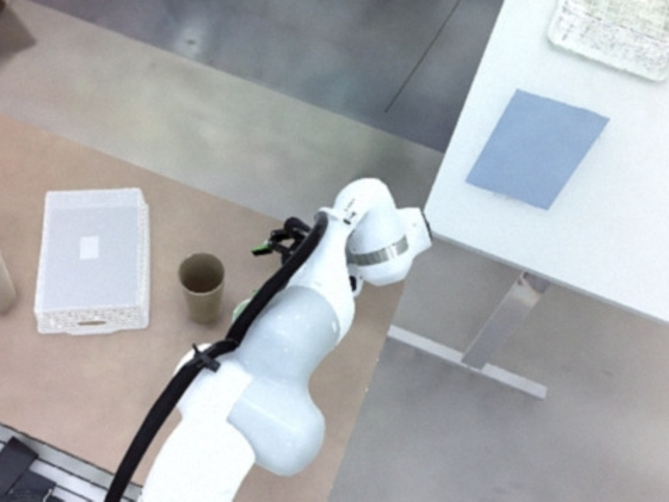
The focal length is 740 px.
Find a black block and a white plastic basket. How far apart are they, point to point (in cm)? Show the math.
Black block: at (18, 460), depth ≈ 142.4 cm
White plastic basket: at (89, 229), depth ≈ 146.2 cm
Offset in the image plane ≈ 46.2 cm
Depth offset = 146.2 - 142.4 = 3.8 cm
Straight-line distance = √(offset in the image plane² + depth offset²) = √(46.2² + 3.8²) = 46.4 cm
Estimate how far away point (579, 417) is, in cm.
235.1
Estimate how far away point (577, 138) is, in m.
1.787
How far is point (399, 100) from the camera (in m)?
2.996
